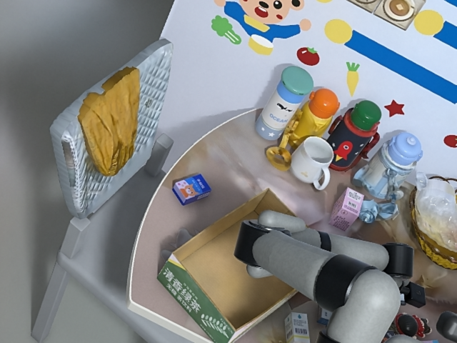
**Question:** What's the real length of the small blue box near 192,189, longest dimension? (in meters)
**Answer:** about 0.08 m

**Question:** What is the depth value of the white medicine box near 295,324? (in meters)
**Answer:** about 1.69 m

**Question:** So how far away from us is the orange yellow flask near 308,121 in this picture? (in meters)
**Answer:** about 1.96 m

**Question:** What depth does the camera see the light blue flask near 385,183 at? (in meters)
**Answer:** about 1.99 m

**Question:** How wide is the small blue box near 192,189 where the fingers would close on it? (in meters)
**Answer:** about 0.05 m

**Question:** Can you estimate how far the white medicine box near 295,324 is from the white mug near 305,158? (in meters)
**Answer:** about 0.42 m

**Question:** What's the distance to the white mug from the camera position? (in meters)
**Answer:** about 1.93 m

